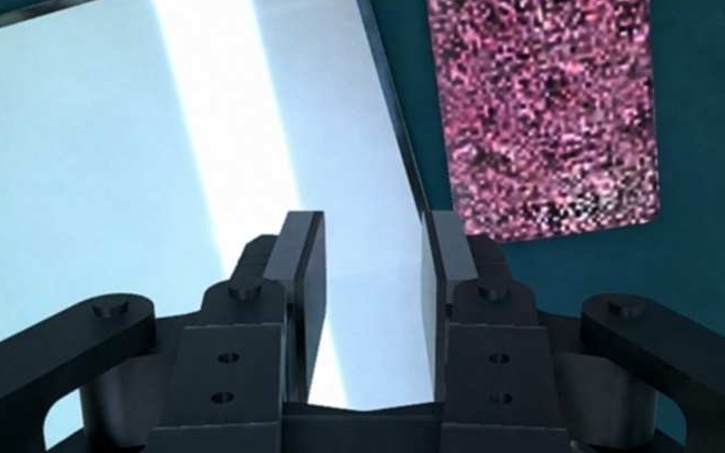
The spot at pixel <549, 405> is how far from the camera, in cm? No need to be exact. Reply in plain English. The spot at pixel <549, 405> lies at roughly 10 cm from the camera.
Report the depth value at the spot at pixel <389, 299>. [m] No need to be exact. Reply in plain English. The distance from the camera to the spot at pixel <389, 299> is 0.26 m.
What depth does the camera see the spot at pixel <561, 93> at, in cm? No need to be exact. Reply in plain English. From the lens, the spot at pixel <561, 93> is about 25 cm away.
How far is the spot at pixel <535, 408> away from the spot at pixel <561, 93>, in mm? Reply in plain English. The spot at pixel <561, 93> lies at a distance from the spot at pixel <535, 408> of about 162 mm.
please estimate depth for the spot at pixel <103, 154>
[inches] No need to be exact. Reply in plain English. Along the camera's viewing axis, the spot at pixel <103, 154> is 10 in out.
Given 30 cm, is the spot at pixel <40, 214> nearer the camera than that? Yes.
